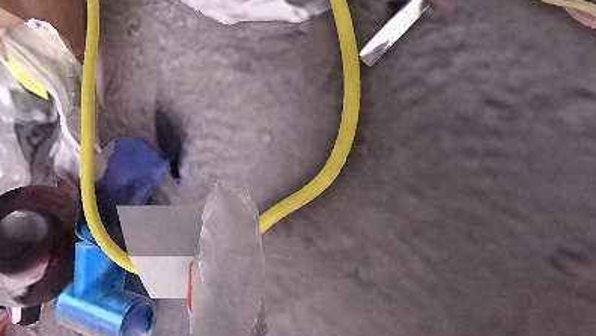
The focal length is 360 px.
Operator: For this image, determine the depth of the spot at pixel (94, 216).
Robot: 18.7 cm
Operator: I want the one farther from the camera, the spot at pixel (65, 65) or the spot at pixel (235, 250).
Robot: the spot at pixel (65, 65)
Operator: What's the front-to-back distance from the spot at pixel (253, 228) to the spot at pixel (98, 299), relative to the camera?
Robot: 10.2 cm
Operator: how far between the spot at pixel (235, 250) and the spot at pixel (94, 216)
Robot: 14.5 cm
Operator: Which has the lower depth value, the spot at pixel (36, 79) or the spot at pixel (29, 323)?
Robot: the spot at pixel (36, 79)
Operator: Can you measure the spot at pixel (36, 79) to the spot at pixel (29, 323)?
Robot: 18.5 cm
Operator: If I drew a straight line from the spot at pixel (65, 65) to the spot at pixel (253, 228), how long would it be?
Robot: 18.9 cm
